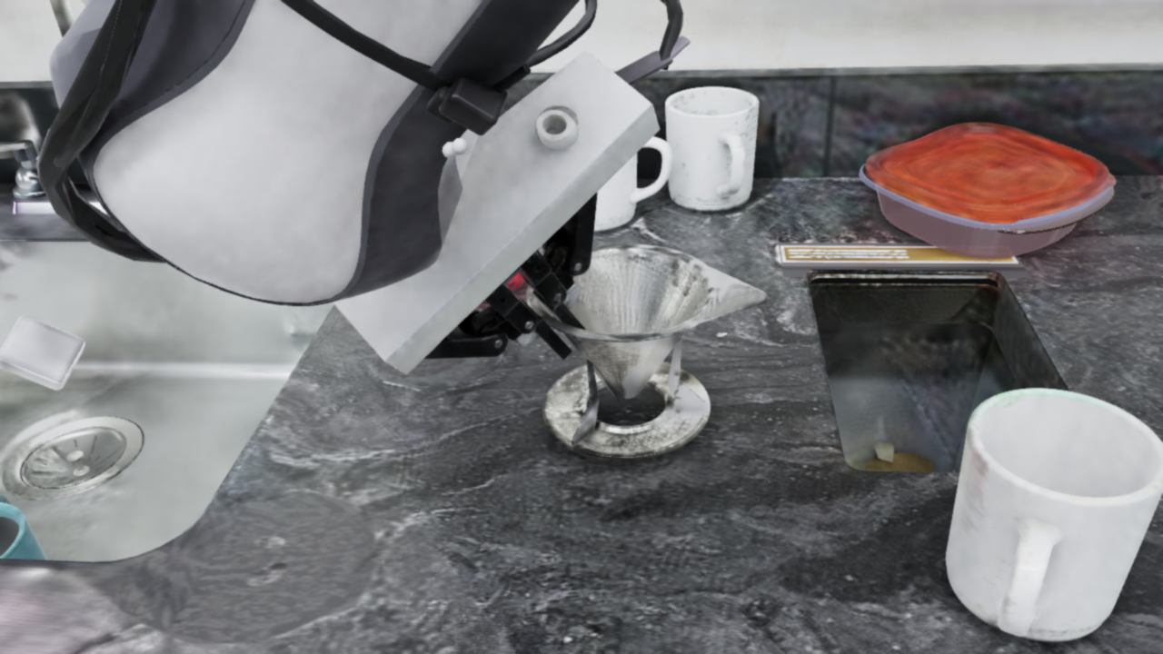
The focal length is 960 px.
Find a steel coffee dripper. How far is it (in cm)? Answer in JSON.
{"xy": [624, 341], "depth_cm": 49.2}
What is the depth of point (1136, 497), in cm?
38.7
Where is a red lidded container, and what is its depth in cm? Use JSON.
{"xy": [954, 239], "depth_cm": 74.2}
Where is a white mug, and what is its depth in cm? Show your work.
Location: (1021, 516)
Endpoints: (1034, 640), (1076, 392)
Size in pixels = sqrt((1076 - 1034)**2 + (640 - 392)**2) = 252 px
Actual size ~ 11.5 cm
Depth = focal length * actual size / size in pixels = 960 * 11.5 / 252 = 43.8 cm
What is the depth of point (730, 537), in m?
0.506
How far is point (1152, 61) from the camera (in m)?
0.838
